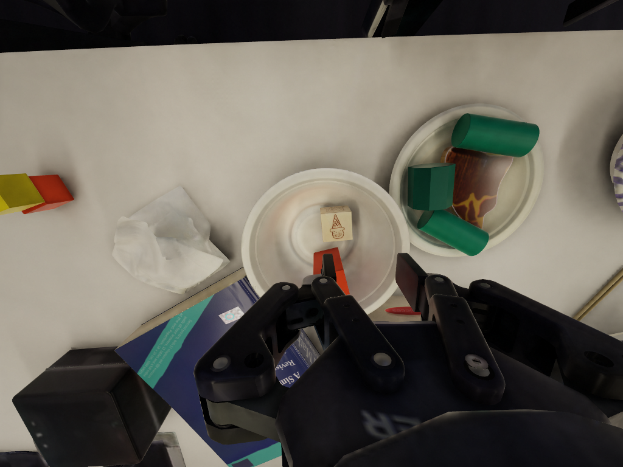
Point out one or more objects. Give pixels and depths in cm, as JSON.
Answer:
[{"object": "green eight sided block", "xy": [431, 179], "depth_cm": 22.2}, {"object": "red cube block", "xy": [52, 200], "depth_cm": 25.1}, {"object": "wooden block", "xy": [337, 225], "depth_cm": 24.1}, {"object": "green cylinder", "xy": [505, 132], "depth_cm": 21.1}, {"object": "white crumpled napkin", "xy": [179, 255], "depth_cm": 23.2}]

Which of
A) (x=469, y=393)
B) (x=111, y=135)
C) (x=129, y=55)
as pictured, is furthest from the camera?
(x=111, y=135)

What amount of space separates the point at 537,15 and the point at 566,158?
100.4 cm

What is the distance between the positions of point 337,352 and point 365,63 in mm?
253

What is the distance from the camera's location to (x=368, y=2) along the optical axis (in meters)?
0.824

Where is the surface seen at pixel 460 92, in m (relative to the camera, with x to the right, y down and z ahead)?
(0.144, -0.136, 0.238)

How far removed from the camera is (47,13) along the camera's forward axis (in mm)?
846

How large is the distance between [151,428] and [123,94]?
400 mm

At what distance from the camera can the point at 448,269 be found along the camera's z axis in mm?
293

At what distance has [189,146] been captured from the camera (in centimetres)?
25.6

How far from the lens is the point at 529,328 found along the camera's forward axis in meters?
0.095

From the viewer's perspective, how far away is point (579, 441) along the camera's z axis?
31 mm

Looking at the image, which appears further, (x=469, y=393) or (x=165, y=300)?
(x=165, y=300)

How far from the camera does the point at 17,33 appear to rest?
446 mm

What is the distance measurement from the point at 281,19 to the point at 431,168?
0.941 meters

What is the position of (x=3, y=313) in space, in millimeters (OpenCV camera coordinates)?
(-402, 104, 321)

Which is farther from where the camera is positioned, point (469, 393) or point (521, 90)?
point (521, 90)

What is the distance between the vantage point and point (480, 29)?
842 mm
